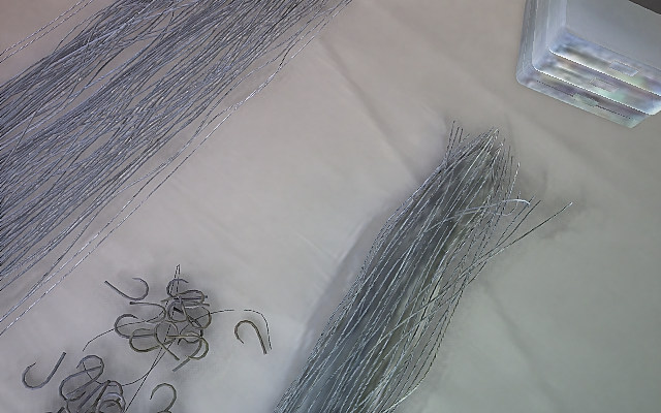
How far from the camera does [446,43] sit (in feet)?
1.023

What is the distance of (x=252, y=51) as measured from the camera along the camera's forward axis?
27.5 centimetres

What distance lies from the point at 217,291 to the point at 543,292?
5.86 inches

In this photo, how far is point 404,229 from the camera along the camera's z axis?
254 millimetres

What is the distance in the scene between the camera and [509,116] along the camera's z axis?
0.303 metres

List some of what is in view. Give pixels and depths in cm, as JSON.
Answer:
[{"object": "flat rectangular box", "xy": [577, 96], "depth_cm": 30.4}, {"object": "small rounded box", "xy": [606, 86], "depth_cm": 29.2}]

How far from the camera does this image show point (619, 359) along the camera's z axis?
0.261 m

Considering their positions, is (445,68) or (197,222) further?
(445,68)

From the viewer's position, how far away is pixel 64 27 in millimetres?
257

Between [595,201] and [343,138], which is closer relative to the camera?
[343,138]

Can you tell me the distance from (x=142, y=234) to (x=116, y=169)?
0.031 meters

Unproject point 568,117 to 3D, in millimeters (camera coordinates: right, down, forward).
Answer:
(130, -49, 313)

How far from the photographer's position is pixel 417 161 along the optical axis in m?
0.276

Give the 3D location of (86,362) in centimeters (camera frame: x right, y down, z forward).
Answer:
(-8.8, 5.6, 20.6)

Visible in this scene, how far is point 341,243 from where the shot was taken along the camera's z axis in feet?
0.818

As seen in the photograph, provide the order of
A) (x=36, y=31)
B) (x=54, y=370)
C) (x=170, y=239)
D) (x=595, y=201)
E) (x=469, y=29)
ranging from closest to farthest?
(x=54, y=370) → (x=170, y=239) → (x=36, y=31) → (x=595, y=201) → (x=469, y=29)

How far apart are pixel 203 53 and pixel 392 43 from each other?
0.326 ft

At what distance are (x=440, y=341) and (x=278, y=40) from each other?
0.532ft
